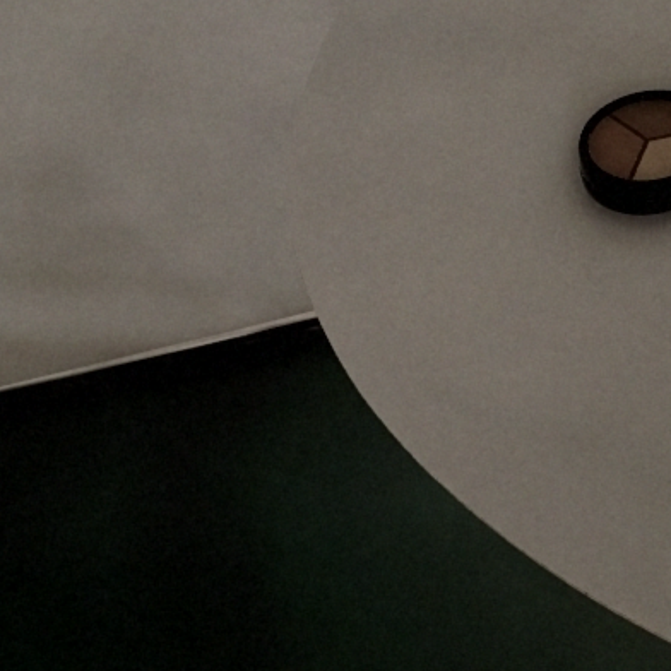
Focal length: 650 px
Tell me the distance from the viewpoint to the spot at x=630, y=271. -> approximately 26.6 centimetres
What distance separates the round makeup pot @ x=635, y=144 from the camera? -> approximately 26.8 centimetres
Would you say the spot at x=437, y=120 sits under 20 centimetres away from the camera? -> no
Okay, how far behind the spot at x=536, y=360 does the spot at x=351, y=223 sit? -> approximately 6.1 centimetres
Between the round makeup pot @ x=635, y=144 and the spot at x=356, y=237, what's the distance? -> approximately 12.3 centimetres
